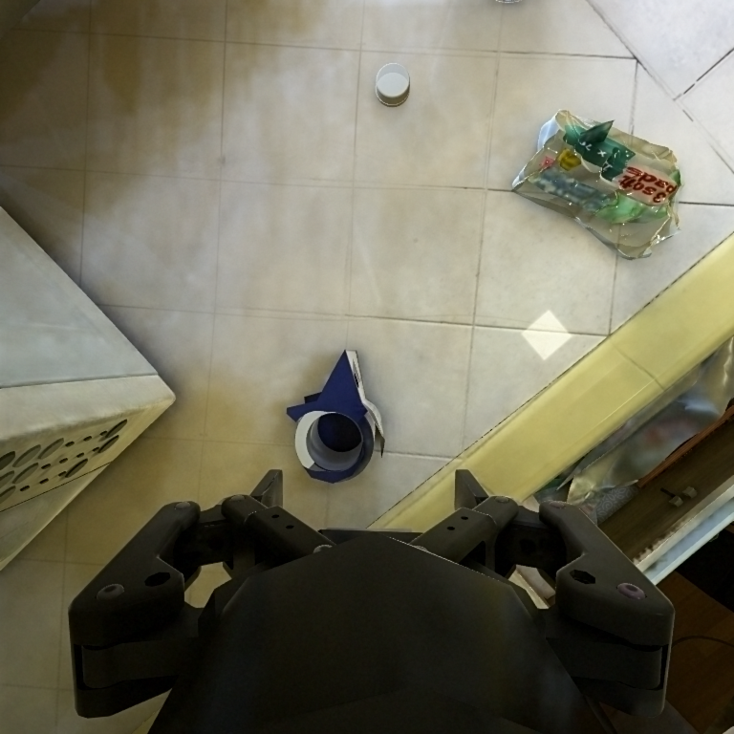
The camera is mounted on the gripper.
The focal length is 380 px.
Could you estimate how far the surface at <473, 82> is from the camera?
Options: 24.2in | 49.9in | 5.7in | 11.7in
11.7in

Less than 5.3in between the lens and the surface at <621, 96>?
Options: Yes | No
No

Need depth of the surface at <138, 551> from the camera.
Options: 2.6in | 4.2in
4.2in

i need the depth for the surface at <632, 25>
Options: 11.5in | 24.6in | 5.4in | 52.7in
11.5in

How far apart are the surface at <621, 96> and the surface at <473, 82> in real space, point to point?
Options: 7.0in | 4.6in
4.6in

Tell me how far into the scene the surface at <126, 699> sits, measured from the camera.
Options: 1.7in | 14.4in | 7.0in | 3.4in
3.4in

